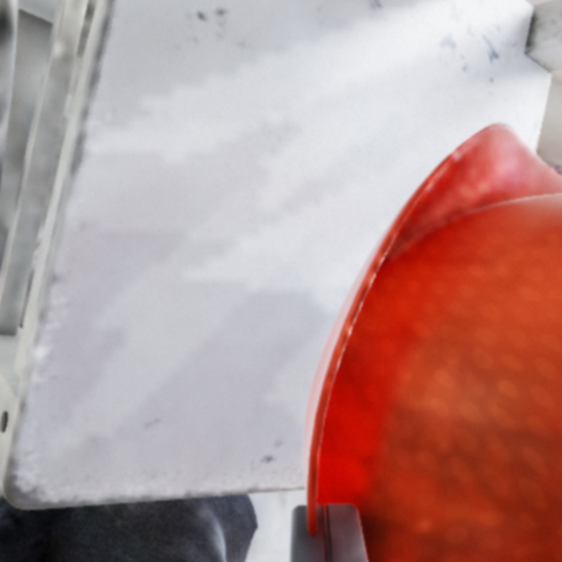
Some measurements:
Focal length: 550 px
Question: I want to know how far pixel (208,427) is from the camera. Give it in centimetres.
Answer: 23.0 centimetres

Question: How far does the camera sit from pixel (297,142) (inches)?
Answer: 9.4 inches

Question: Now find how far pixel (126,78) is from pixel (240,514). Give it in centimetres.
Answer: 41.1 centimetres

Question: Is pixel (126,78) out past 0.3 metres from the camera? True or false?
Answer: false

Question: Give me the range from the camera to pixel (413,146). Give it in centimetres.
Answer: 27.9 centimetres

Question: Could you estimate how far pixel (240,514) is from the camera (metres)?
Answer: 0.493 metres

